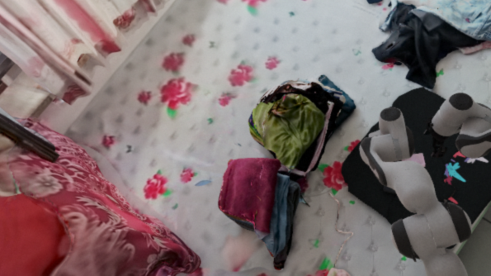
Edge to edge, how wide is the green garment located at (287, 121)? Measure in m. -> 0.30 m.
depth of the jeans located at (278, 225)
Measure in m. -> 2.16 m.
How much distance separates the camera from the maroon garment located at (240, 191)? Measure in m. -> 2.19 m.
